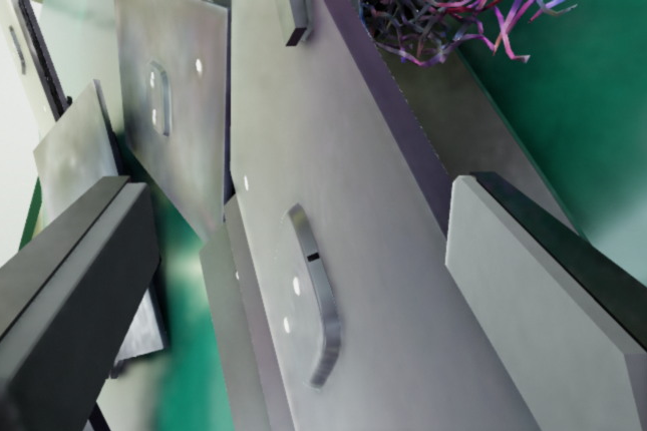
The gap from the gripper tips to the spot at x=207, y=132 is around 40.8 cm.
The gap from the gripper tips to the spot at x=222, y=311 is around 38.1 cm.
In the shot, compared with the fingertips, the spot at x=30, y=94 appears higher.
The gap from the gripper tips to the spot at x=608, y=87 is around 21.6 cm.
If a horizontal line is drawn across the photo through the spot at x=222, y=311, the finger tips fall above it.
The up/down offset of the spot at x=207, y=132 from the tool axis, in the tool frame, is 9.4 cm down.
